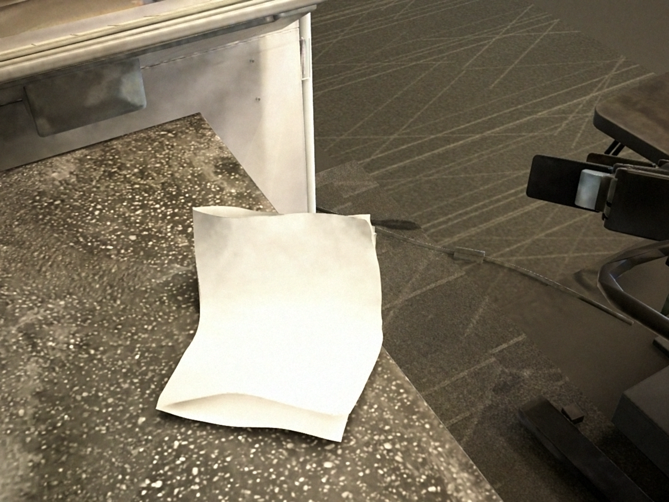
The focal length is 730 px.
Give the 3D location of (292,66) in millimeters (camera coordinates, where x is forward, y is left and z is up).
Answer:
(1018, 58, 258)

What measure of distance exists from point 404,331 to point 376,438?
1.179m

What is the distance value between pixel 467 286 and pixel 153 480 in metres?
1.335

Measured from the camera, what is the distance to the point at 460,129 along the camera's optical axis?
2.089 metres

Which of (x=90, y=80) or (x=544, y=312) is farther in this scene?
(x=544, y=312)

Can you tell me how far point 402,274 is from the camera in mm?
1668

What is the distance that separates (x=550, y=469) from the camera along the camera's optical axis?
1.304m

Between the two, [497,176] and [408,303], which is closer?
[408,303]

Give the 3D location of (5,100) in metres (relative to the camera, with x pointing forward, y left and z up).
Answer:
(0.782, 0.354, 0.162)

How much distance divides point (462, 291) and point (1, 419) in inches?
52.04

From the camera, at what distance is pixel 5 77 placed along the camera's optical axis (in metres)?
0.521

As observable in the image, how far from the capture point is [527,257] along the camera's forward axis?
1703 mm

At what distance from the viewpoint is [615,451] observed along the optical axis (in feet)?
4.357

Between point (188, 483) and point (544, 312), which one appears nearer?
point (188, 483)

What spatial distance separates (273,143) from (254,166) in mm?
46

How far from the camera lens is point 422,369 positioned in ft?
4.827

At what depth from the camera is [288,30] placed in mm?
980

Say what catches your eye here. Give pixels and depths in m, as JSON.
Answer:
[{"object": "bent white paper", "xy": [321, 298], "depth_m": 0.407}]
